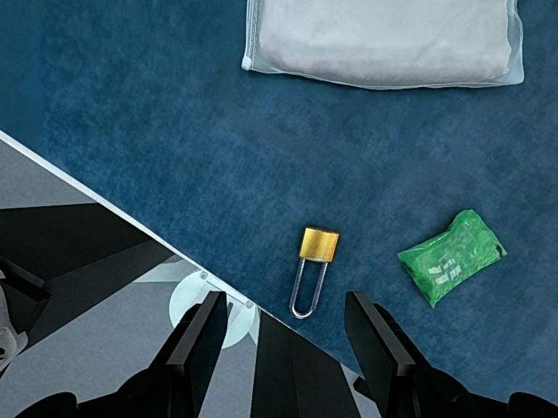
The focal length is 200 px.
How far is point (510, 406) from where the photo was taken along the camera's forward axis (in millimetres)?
45

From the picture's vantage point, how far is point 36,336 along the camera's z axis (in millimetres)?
274

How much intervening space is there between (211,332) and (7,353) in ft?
1.07

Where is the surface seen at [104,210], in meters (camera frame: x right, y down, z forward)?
(-0.368, 0.002, 0.416)

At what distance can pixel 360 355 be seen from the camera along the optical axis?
0.08 meters

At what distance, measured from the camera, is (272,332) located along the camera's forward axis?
506 mm

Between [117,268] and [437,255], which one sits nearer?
[437,255]

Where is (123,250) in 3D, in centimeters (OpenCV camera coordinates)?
(-27.3, 7.2, 34.7)

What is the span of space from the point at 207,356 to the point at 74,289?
354mm

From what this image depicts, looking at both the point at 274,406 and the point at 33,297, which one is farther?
the point at 274,406

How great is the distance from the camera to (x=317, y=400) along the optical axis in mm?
312

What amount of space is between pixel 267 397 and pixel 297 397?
0.10 meters

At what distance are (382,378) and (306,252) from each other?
155 millimetres

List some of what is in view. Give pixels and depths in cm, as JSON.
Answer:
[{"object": "gold padlock", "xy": [325, 239], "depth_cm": 21.4}, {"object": "green sachet", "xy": [422, 261], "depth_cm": 22.2}]

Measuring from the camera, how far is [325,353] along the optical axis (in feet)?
1.45

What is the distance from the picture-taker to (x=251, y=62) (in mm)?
196

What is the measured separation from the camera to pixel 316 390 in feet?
1.09

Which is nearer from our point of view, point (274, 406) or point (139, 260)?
point (274, 406)
